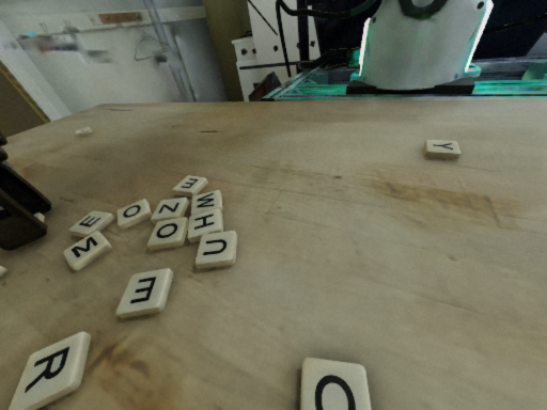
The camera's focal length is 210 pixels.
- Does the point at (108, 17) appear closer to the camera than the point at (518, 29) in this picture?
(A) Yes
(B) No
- B
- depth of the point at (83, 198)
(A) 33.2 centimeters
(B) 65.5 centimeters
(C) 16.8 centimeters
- C
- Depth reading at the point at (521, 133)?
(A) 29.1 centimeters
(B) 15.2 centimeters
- B
